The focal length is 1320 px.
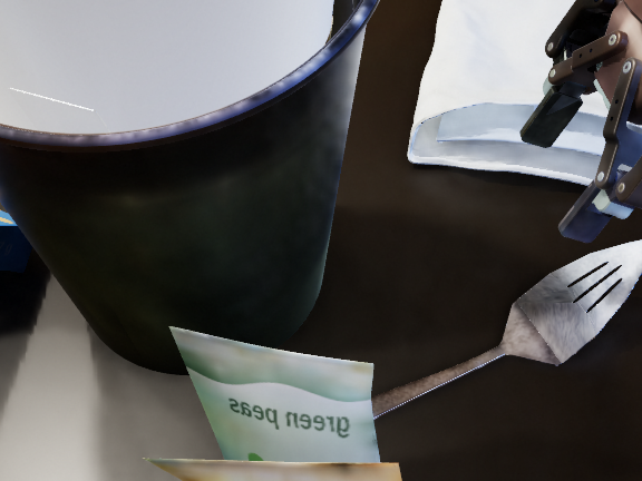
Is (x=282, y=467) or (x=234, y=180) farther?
(x=234, y=180)

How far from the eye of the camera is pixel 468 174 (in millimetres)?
944

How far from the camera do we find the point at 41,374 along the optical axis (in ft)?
2.816

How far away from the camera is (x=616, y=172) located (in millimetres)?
688

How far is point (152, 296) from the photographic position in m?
0.751

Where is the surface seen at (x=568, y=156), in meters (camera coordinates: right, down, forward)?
(0.177, -0.060, 0.941)

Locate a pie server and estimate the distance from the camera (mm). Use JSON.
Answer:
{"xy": [557, 321], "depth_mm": 843}

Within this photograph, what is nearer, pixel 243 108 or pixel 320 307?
pixel 243 108

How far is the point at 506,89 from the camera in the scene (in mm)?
949

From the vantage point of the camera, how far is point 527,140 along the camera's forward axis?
77.8 cm

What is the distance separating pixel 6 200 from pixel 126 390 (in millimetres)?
181

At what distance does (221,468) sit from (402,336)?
27.8 centimetres

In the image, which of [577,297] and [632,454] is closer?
[632,454]

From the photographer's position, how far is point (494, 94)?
0.929 meters

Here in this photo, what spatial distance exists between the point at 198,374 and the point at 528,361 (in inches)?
10.23

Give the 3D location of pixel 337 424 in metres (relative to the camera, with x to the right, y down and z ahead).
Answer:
(0.008, 0.092, 0.662)

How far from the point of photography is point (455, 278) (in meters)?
0.884

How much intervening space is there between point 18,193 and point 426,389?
0.288 m
